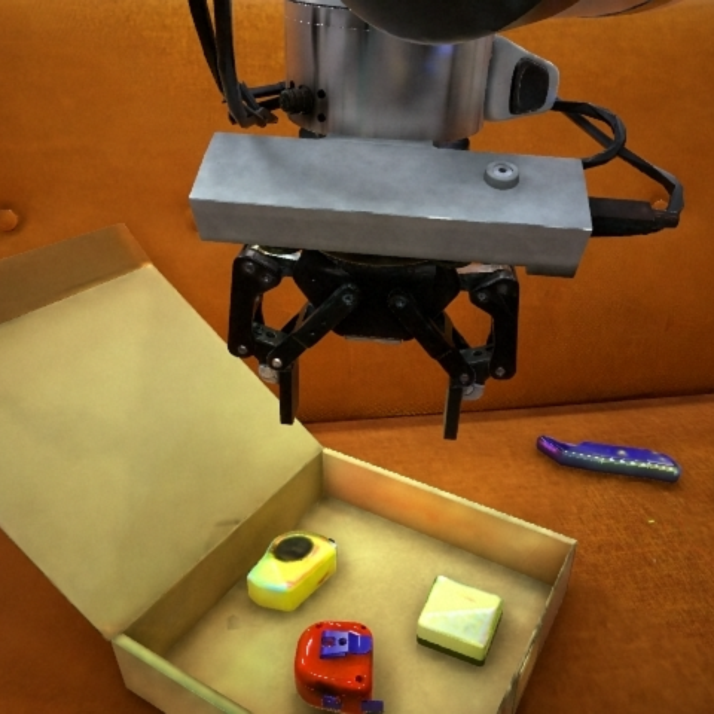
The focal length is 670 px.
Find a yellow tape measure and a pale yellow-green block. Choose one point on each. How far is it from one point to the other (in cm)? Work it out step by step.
Yellow tape measure: pixel (278, 583), depth ≈ 50.4 cm
Pale yellow-green block: pixel (454, 625), depth ≈ 47.9 cm
Gap across the image ≈ 13.2 cm
Depth gap = 50.4 - 47.9 = 2.5 cm
Straight-line distance = √(gap across the image² + depth gap²) = √(13.2² + 2.5²) = 13.4 cm
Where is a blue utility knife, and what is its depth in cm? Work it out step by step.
Position in the image: (662, 472)
Edge pixels: (537, 448), (681, 469)
Size in the image = √((681 - 537)² + (469 - 448)²) = 146 px
Physical size ≈ 14.1 cm
Depth = focal length · physical size / size in the image = 670 · 14.1 / 146 = 64.7 cm
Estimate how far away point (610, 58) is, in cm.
76.6
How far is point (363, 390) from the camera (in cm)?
76.7
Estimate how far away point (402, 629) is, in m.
0.501
